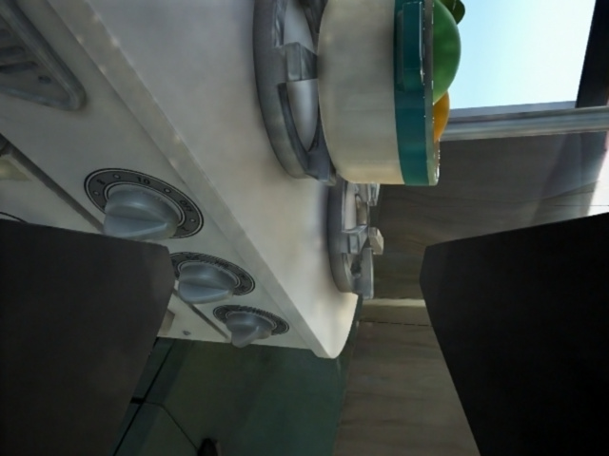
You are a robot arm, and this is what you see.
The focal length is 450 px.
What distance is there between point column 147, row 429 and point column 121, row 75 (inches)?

57.8 inches

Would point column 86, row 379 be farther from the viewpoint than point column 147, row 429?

no

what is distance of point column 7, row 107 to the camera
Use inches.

7.0 inches

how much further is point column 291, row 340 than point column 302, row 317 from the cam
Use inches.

2.5 inches

